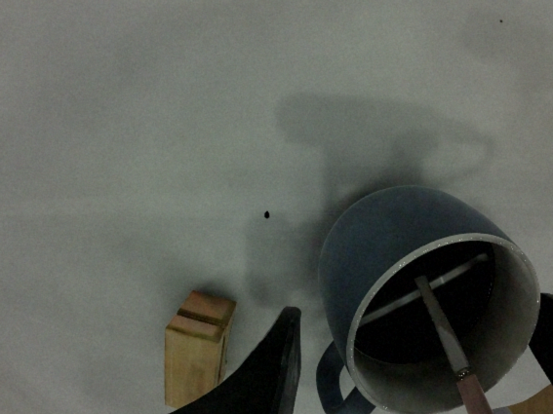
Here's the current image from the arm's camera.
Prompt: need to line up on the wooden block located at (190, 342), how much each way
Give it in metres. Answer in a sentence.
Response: The sideways and vertical offset from the gripper's axis to the wooden block located at (190, 342) is 0.105 m left and 0.030 m down.

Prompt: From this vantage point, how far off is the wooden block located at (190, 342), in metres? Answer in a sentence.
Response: From where the picture was taken, the wooden block located at (190, 342) is about 0.150 m away.

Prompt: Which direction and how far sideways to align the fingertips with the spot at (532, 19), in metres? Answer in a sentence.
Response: The side offset from the fingertips to the spot at (532, 19) works out to 0.102 m right.

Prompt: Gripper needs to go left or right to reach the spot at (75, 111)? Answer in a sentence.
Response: With respect to the fingers, the spot at (75, 111) is located on the left.

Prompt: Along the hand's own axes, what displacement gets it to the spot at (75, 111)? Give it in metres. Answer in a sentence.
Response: It's 0.195 m left, 0.093 m up and 0.076 m forward in the gripper's frame.

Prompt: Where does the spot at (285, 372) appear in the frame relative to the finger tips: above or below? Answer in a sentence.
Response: In the frame, the spot at (285, 372) is below the finger tips.

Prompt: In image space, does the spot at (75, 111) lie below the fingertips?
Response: No.

